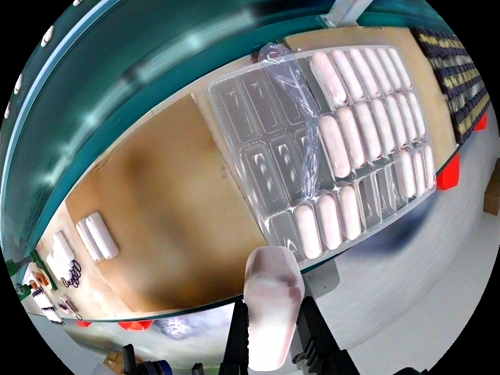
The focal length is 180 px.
how far to strafe and how far to raise or lower to aim at the crumpled plastic bag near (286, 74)
I need it in millimeters.
=> 42 mm right / 207 mm up
Going 100 mm along the direction the fingers point: short of the brown cardboard sheet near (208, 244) still?
=> yes
Do we move right or left to line up with the brown cardboard sheet?
=> left
